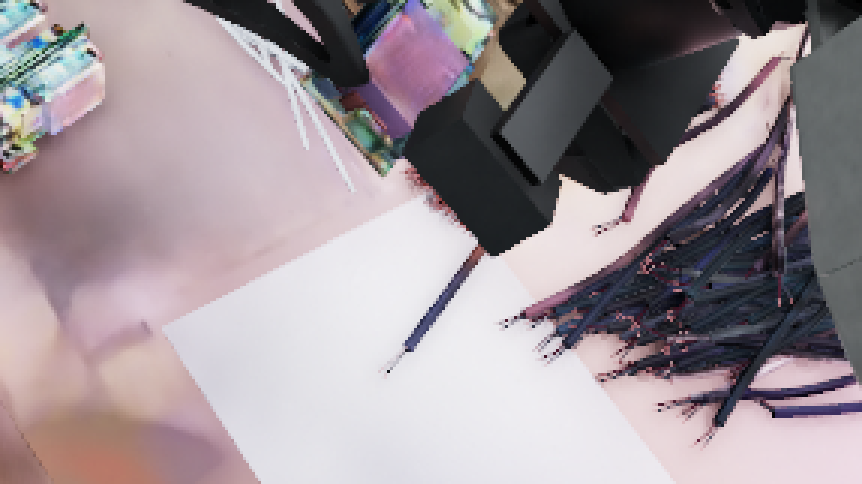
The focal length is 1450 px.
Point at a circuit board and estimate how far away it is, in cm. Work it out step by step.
Pixel: (31, 109)
Edges: (18, 71), (58, 132)
Apparent span = √((58 − 18)² + (132 − 71)²) = 73 px
Physical span ≈ 4.5 cm
Distance = focal length × physical span ÷ apparent span = 1450 × 4.5 ÷ 73 = 89.4 cm
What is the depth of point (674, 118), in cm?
47.8
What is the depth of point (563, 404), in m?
0.832
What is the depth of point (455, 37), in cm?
55.8
